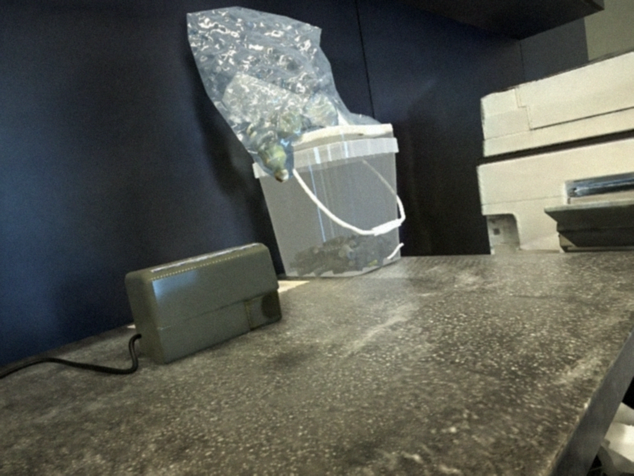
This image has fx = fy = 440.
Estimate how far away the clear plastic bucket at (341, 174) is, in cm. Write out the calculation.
Physical size: about 23.4 cm
Opposite edges: (321, 138), (349, 276)
Size in pixels = sqrt((349 - 321)^2 + (276 - 138)^2) = 141 px
Distance from the camera = focal length * physical size / size in pixels = 440 * 23.4 / 141 = 73.0 cm
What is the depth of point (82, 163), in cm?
65.4
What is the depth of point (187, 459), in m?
0.276
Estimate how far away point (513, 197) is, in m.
1.012
